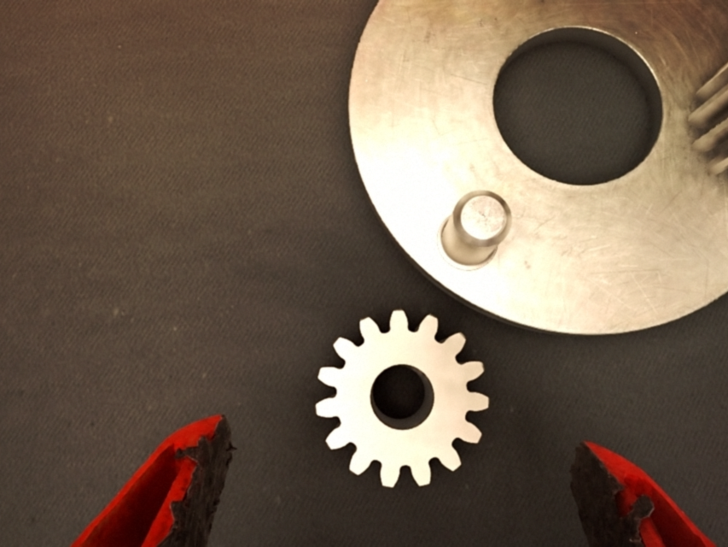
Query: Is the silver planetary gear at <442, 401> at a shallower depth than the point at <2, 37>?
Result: yes
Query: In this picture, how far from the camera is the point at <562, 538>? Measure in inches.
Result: 5.9 in
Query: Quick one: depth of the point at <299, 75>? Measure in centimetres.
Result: 17.5 cm
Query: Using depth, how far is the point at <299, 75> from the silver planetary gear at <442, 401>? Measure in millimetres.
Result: 110 mm
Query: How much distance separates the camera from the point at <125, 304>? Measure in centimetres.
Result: 16.4 cm
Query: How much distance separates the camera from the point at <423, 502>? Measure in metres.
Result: 0.152 m
